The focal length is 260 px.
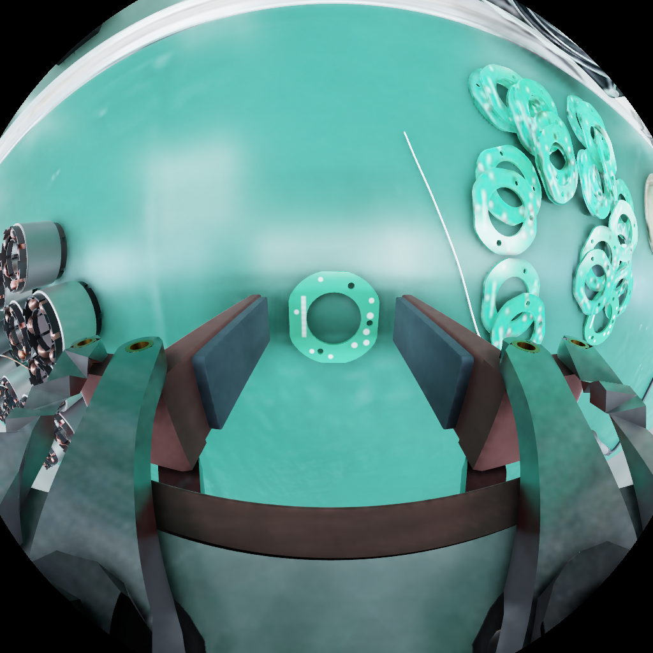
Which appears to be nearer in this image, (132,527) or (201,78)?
(132,527)

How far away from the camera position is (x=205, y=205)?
0.10 meters

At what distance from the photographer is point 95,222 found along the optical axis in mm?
101

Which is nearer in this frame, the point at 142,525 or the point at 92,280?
the point at 142,525

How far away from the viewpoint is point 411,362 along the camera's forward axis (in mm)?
83

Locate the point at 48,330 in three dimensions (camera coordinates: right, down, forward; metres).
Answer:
(-0.171, 0.002, 0.093)

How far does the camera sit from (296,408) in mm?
134

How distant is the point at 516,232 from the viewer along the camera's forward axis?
0.334 feet

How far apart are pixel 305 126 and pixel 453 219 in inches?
3.08

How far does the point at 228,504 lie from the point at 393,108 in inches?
5.45

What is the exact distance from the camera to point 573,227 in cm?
9.7

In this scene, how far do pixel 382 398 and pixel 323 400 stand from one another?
0.03 meters

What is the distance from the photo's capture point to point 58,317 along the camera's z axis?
0.08 metres

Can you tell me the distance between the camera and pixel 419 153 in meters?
0.09

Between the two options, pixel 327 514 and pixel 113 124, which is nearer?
pixel 327 514

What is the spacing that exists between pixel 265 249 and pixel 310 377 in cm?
6.5

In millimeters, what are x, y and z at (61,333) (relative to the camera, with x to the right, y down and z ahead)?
(-138, 3, 85)
